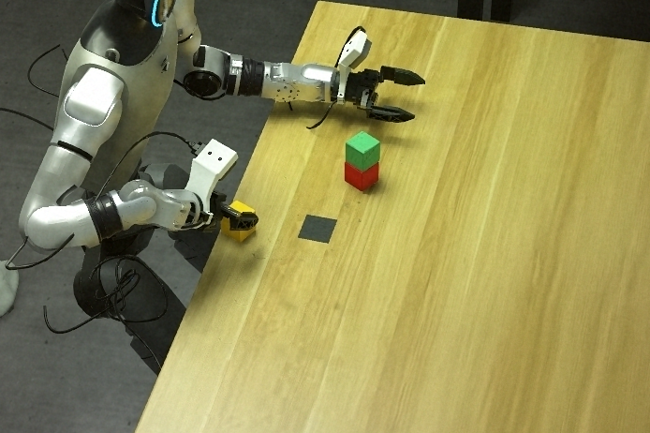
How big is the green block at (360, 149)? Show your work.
Real span ≈ 6.2 cm
Endpoints: (346, 141), (378, 161)
Span in pixels = √((378 - 346)² + (161 - 141)²) = 38 px
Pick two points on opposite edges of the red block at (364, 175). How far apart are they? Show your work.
Real span ≈ 5.4 cm
Endpoints: (344, 175), (378, 176)
Span in pixels = √((378 - 344)² + (176 - 175)²) = 34 px
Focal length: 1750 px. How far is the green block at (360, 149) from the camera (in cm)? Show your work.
Distance = focal length · real span / span in pixels = 1750 · 6.2 / 38 = 285.5 cm
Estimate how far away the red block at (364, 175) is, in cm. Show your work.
Distance = focal length · real span / span in pixels = 1750 · 5.4 / 34 = 277.9 cm
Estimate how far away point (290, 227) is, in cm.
274.3
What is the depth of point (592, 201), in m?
2.775
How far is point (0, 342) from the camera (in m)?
3.652
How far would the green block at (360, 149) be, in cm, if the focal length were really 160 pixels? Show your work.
Distance = focal length · real span / span in pixels = 160 · 6.2 / 38 = 26.1 cm
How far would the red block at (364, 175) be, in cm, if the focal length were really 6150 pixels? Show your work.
Distance = focal length · real span / span in pixels = 6150 · 5.4 / 34 = 976.8 cm
